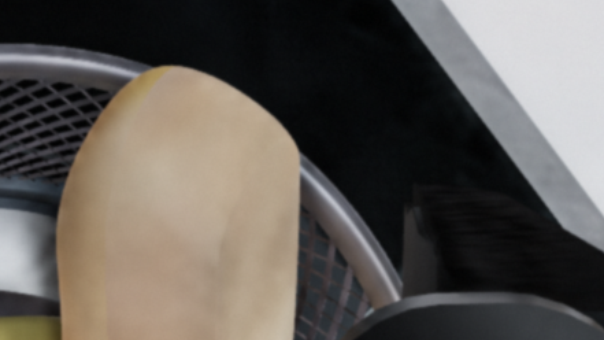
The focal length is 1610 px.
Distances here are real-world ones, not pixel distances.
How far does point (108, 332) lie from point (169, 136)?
2.4 cm

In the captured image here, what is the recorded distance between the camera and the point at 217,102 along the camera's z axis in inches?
6.98

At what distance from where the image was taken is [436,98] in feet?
0.853

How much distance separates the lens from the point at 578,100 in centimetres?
27.1

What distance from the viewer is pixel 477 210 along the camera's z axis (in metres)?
0.156

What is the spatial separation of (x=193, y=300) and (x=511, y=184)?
0.099 m

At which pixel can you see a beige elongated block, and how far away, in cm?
(169, 255), 17.2 cm

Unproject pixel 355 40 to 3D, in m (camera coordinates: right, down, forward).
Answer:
(0.009, -0.021, 0.257)

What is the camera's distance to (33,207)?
24.0 centimetres

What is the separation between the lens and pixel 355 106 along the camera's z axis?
0.841 feet

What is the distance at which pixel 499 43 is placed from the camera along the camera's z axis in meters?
0.268

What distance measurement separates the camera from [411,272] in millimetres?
161

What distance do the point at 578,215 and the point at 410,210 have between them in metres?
0.101

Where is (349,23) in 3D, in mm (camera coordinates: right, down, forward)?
(8, -23, 257)

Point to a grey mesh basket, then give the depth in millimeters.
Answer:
(17, 228), 239 millimeters

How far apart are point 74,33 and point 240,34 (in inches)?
1.03
